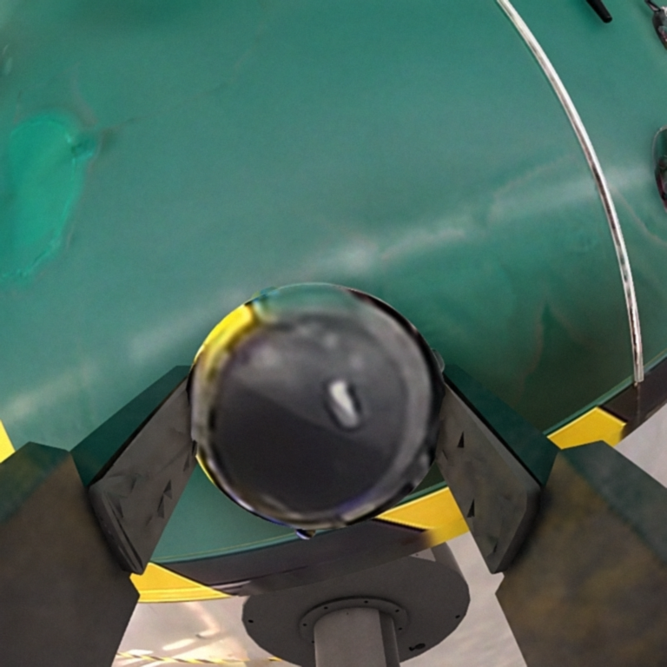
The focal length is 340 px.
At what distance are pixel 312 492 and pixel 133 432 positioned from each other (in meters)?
0.034

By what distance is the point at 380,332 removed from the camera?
0.055 meters

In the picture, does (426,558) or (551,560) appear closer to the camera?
(551,560)

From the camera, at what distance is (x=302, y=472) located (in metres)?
0.058

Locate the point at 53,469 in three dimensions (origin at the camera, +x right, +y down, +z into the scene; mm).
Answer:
(-26, 13, 23)

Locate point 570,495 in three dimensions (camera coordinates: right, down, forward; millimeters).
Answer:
(23, 15, 25)

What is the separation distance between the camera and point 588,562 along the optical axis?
20mm

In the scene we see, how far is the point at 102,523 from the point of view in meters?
0.028

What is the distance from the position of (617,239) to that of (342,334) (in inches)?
3.48

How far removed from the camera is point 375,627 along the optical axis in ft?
1.694

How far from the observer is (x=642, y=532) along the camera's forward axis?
0.015 meters

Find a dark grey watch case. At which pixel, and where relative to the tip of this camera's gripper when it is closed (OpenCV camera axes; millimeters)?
[315, 430], offset (1, 2, -11)

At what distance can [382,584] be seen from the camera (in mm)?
570

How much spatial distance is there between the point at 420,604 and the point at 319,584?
24.8 centimetres

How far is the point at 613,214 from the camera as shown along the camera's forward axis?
0.072 m

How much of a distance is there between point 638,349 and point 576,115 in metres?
0.074

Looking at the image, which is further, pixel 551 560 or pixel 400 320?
pixel 400 320

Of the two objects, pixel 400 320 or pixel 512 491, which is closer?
pixel 512 491
